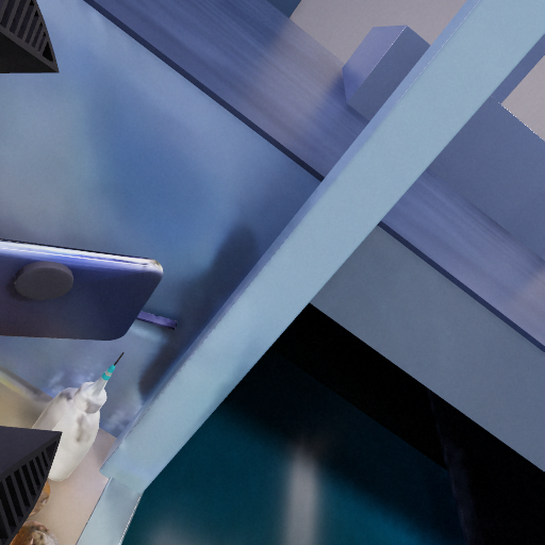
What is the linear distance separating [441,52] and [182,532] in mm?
396

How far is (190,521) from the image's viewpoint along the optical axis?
18.83 inches

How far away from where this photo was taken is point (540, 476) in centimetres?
105.4

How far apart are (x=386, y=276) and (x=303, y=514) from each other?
289mm

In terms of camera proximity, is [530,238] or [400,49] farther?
[530,238]

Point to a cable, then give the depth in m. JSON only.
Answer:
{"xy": [172, 323], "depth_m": 0.438}

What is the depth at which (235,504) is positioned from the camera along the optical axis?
525mm

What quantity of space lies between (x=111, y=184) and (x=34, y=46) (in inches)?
10.67

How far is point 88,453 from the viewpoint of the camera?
46.4 cm

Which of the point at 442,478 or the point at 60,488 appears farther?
the point at 442,478

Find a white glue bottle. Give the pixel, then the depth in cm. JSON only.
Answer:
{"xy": [84, 417], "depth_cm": 40.6}

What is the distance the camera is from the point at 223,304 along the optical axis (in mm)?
434

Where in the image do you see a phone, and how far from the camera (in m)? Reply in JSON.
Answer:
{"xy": [44, 303], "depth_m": 0.316}

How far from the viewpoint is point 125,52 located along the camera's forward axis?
0.371 metres

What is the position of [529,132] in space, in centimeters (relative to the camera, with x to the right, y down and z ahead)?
(41.2, -22.5, 92.9)

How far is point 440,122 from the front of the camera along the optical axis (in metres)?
0.329

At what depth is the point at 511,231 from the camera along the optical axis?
3.263 feet

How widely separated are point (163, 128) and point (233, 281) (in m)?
0.119

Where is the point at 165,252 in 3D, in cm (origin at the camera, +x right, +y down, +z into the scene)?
(-7.8, -1.4, 42.3)

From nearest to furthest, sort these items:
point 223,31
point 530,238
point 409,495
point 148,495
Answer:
point 148,495, point 223,31, point 409,495, point 530,238
